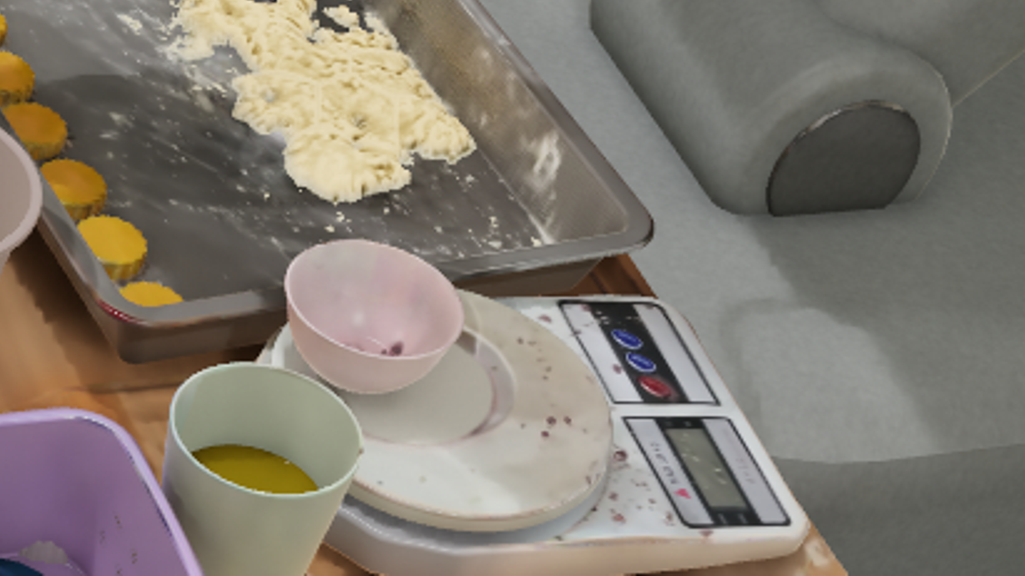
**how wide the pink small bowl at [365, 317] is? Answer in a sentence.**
I'd put it at 0.08 metres.

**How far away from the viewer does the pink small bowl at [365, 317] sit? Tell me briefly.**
Roughly 1.73 metres.

